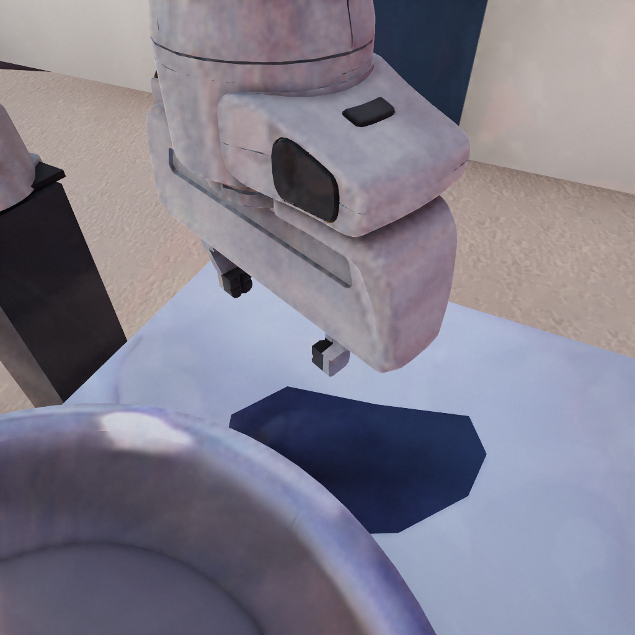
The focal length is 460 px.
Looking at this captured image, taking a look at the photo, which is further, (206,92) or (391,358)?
(391,358)

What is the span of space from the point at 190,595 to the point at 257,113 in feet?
0.827

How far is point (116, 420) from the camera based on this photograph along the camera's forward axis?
0.892 feet

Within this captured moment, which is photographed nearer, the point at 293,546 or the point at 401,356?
the point at 401,356

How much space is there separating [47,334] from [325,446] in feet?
1.642

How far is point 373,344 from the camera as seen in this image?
7.95 inches

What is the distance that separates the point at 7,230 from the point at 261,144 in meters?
0.530

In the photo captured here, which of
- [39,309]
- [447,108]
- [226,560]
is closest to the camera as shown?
[226,560]

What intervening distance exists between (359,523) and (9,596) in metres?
0.201

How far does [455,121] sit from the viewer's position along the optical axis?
6.188 feet

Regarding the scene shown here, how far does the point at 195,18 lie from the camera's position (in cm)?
15.0

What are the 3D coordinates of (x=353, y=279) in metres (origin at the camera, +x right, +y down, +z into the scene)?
(0.015, -0.016, 0.192)

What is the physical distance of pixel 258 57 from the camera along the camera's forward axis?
152 mm

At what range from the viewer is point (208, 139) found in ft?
0.579

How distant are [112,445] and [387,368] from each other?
173mm

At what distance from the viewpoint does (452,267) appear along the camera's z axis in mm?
198

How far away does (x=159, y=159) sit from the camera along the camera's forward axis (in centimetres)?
27.3

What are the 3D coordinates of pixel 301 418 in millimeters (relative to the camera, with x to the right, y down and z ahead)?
(-14, 84, 386)

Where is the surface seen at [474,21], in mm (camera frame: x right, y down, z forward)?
(554, -1047, 1642)

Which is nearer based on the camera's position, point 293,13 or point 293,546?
point 293,13

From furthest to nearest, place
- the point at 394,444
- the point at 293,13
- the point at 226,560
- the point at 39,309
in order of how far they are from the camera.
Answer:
the point at 39,309
the point at 394,444
the point at 226,560
the point at 293,13

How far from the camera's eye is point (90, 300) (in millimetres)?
708

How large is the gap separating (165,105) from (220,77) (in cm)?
3.9
